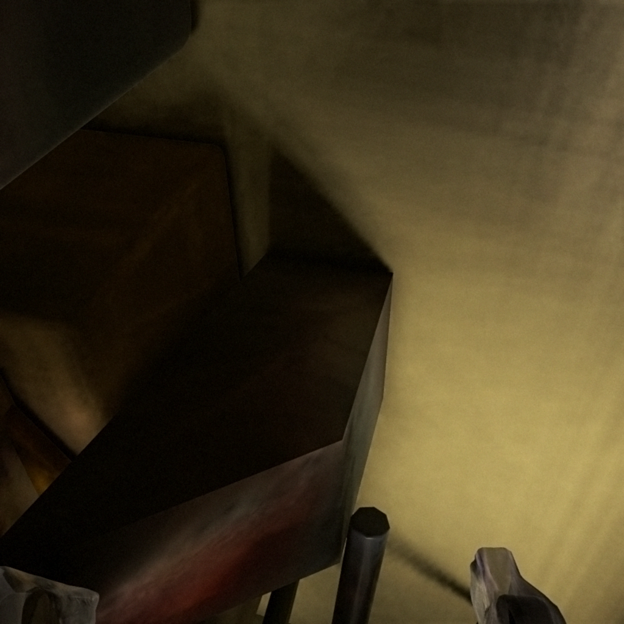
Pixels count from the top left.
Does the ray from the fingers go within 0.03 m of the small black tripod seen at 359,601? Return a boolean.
false

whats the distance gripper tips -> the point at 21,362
about 0.066 m

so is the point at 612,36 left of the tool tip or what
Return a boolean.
false

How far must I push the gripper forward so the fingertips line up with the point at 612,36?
about 0.080 m

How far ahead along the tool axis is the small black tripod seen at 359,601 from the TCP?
about 0.011 m

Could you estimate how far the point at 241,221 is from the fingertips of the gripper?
about 0.112 m

